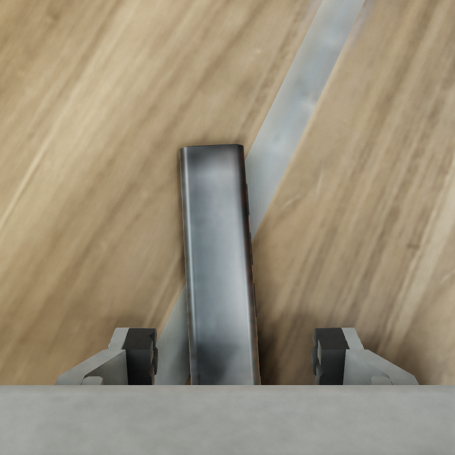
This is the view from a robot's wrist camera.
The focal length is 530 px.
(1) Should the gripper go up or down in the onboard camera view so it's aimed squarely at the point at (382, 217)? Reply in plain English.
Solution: Direction: up.
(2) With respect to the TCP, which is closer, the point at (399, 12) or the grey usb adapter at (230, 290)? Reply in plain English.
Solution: Closest is the grey usb adapter at (230, 290).
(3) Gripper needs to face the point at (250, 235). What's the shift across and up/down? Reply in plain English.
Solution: Move 0.7cm right and 3.1cm up.
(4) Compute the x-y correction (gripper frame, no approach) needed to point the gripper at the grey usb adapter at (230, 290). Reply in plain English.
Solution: The gripper should go 0.1cm left and 1.3cm up.
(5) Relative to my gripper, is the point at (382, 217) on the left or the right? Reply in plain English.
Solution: Looks like right.
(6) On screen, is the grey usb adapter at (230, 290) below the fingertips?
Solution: No.
